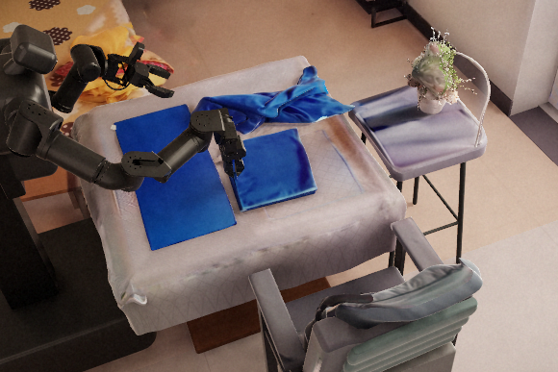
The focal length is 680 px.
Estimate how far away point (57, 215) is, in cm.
333.3
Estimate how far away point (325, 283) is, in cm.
287.7
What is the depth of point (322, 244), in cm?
220.2
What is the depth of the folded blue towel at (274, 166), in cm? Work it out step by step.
True size ≈ 27.5 cm
Endpoints: (233, 177), (308, 158)
Apparent size = √((308 - 233)² + (177 - 158)²) = 77 px
Distance = focal length · true size / apparent size = 680 · 27.5 / 77 = 242.9 cm
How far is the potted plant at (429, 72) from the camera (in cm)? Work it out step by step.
True size ≈ 16.5 cm
Endpoints: (408, 77), (454, 68)
Apparent size = √((454 - 408)² + (77 - 68)²) = 47 px
Distance = focal length · true size / apparent size = 680 · 16.5 / 47 = 238.7 cm
